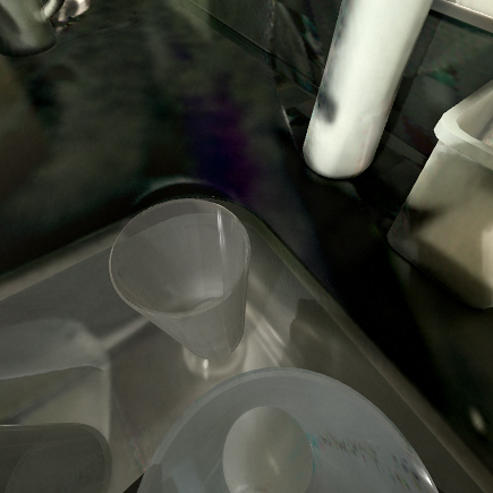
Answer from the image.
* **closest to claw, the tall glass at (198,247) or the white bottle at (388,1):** The tall glass.
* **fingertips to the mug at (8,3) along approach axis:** 17.6cm.
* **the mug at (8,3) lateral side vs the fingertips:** Left.
